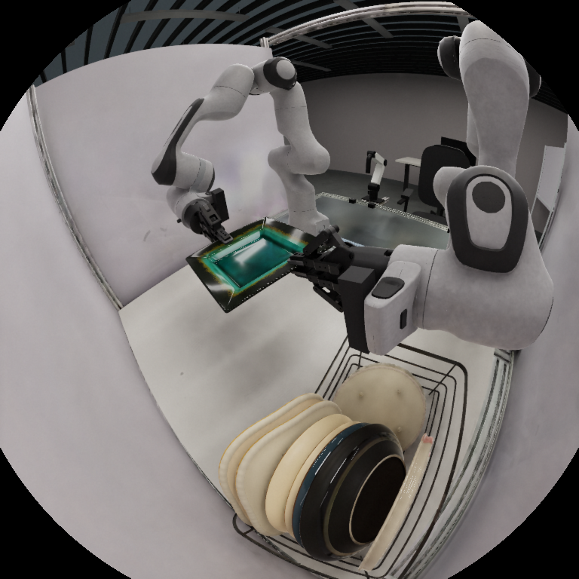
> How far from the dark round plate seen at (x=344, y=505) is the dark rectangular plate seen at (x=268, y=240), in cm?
45.5 cm
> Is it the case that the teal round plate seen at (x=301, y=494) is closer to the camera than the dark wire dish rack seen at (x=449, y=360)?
Yep
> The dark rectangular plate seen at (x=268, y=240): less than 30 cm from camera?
Nope
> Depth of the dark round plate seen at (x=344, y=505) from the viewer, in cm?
16.1 cm
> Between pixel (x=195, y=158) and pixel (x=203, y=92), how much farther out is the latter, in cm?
11.8 cm
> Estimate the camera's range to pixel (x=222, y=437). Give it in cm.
38.1 cm
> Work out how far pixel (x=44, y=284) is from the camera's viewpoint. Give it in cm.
21.1 cm
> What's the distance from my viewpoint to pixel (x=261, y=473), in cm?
19.2 cm
